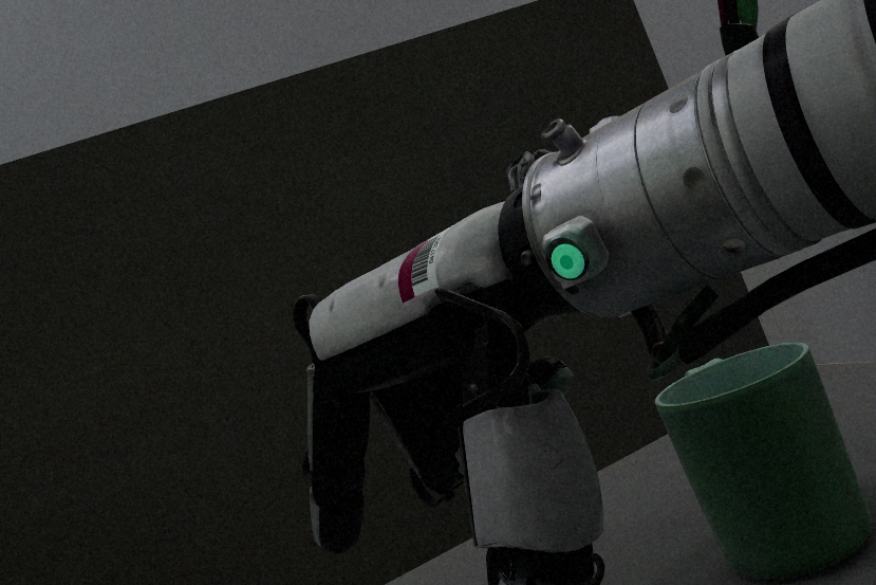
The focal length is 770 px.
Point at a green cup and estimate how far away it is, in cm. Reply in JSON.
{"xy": [791, 485], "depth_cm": 37.6}
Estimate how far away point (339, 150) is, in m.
0.859
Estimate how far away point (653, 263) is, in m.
0.217
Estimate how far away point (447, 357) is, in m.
0.253
